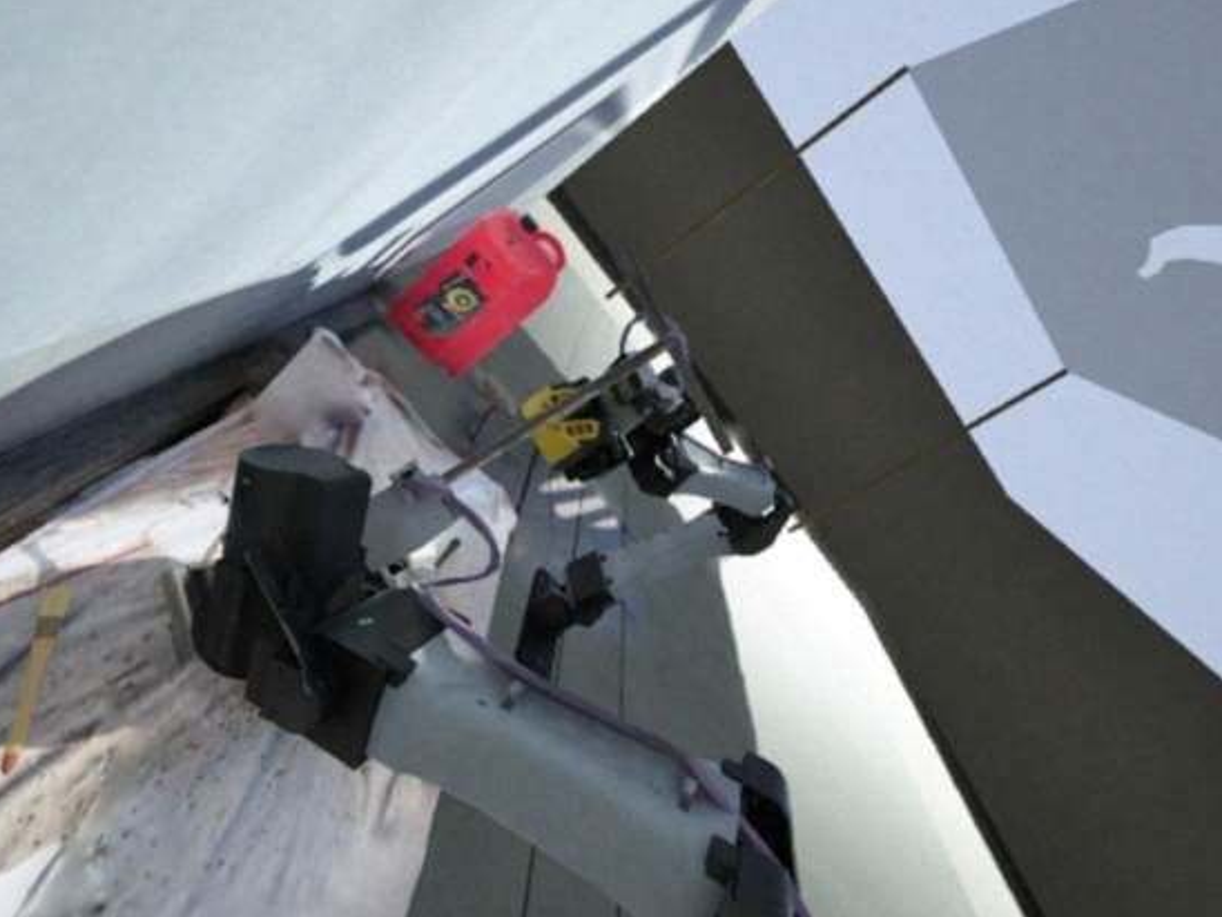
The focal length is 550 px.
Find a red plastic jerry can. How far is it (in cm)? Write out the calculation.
Location: (513, 264)
Endpoints: (417, 350), (542, 232)
Size in pixels = √((542 − 417)² + (350 − 232)²) = 172 px
Physical size ≈ 33.9 cm
Depth = focal length × physical size ÷ size in pixels = 550 × 33.9 ÷ 172 = 108.4 cm
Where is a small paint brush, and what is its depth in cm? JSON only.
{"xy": [50, 616], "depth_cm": 40.6}
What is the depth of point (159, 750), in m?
0.42
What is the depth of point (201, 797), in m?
0.42
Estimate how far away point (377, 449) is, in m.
0.82
